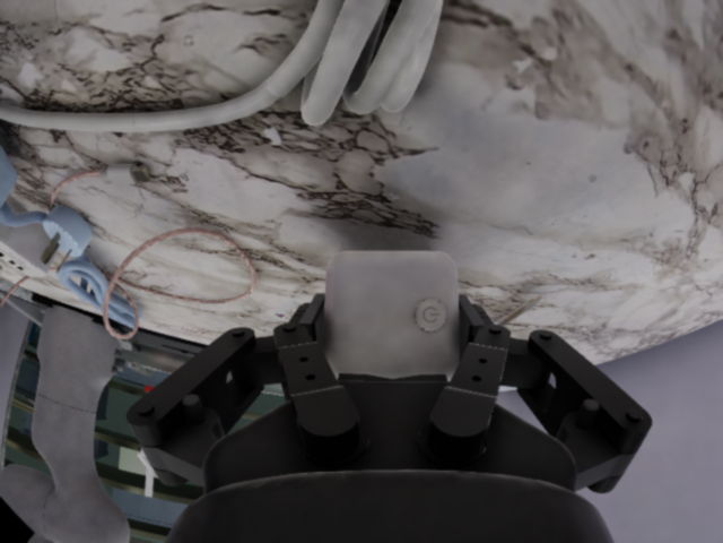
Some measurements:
Operator: distance the spot at 106,69 and the pink charging cable located at 150,242
Report lengths in mm.
Robot: roughly 86 millimeters
Operator: Give me the range from the camera to the pink charging cable located at 150,242. Report lengths in mm.
Robot: roughly 136 millimeters
Operator: How far is it from the spot at 391,352 over to the spot at 379,369 in mm?
Robot: roughly 8 millimeters
Operator: Which is nearer to the camera, would you say: the spot at 293,526 or the spot at 205,14?
Robot: the spot at 293,526
Operator: Along the viewing direction, how far away is the spot at 379,369 in mm?
Robot: roughly 125 millimeters
Operator: What distance is the spot at 452,17 from the camera at in mm?
Robot: roughly 65 millimeters
Operator: At what distance from the camera does the spot at 391,352 appear in mm?
Robot: roughly 127 millimeters
Operator: Camera-to-spot at 234,378 range in mm?
Robot: roughly 109 millimeters
